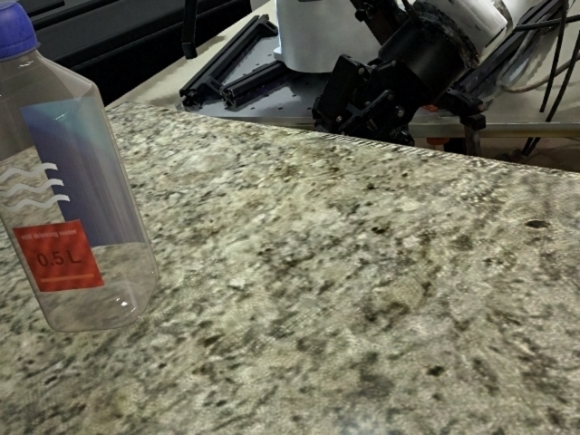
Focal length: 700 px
Q1. Point (69, 388) or point (172, 122): which one is nearer the camera?
A1. point (69, 388)

Q2. Camera distance of the bottle near (110, 249)? I need it in m.
A2. 0.376

Q3. Could you work out the distance between the bottle near (110, 249) and point (314, 255)? I need it in m.
A3. 0.124

Q4. So how far away from us is point (198, 417) in this picture? I need it in m.
A4. 0.328

